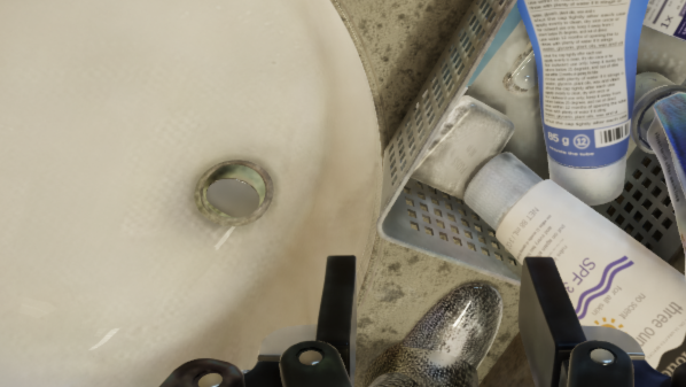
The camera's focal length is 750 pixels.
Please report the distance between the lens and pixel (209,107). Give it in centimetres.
51.4 cm
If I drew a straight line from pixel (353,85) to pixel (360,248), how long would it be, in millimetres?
96 mm
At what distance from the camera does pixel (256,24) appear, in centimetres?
48.1 cm
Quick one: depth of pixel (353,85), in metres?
0.438 m
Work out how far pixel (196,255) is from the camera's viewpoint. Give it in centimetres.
57.7 cm
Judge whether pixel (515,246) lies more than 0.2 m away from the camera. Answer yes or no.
yes
